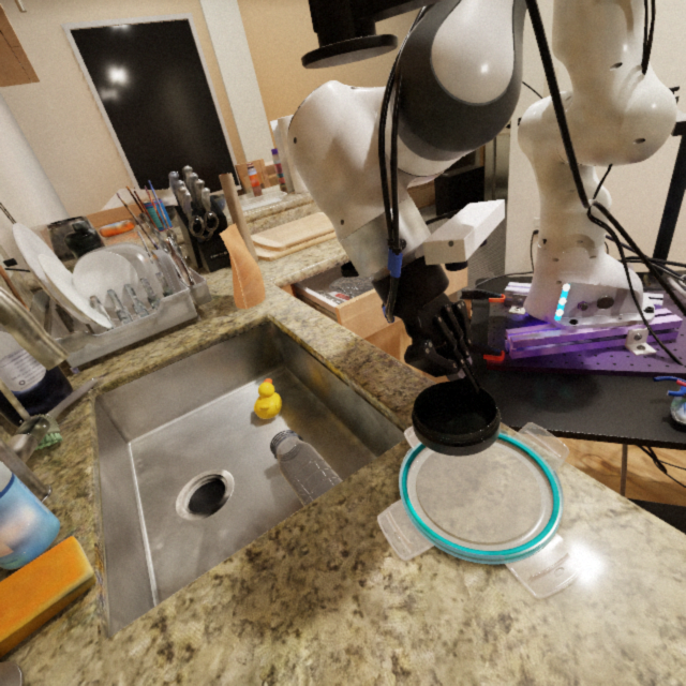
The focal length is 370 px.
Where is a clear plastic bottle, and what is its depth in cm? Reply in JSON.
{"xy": [301, 475], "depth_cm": 58.4}
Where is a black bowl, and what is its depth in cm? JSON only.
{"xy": [437, 424], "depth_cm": 43.1}
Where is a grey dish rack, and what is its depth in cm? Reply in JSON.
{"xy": [91, 342], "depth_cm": 80.4}
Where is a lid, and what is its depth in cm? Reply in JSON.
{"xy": [440, 505], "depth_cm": 39.2}
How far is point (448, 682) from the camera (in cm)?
27.8
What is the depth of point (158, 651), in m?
0.331
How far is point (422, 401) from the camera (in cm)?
45.3
